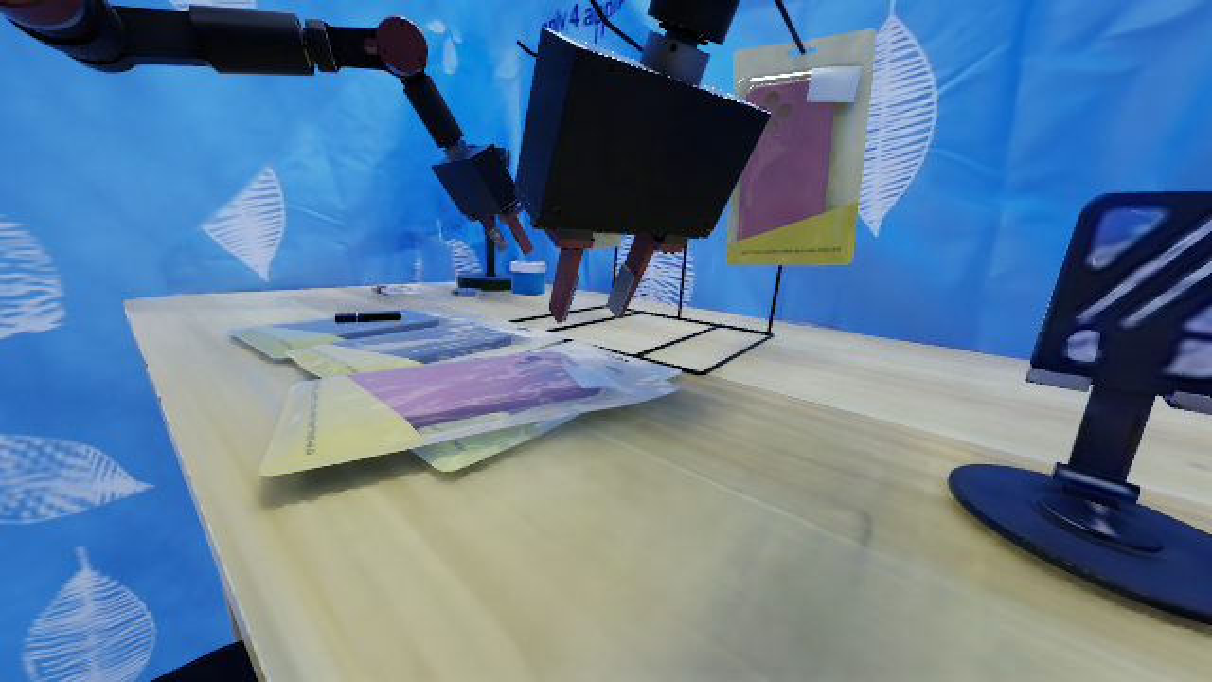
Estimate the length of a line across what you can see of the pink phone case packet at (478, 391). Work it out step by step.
True span ≈ 20.9 cm
Endpoints: (274, 431), (626, 363)
Span in pixels = √((626 − 274)² + (431 − 363)²) = 359 px
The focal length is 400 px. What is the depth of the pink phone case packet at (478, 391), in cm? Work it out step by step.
Depth = focal length × true span / span in pixels = 400 × 20.9 / 359 = 23.3 cm
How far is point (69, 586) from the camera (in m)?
0.54
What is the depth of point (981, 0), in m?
0.43
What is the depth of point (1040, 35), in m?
0.41
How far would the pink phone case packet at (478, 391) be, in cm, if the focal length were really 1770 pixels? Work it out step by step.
Depth = focal length × true span / span in pixels = 1770 × 20.9 / 359 = 103.0 cm
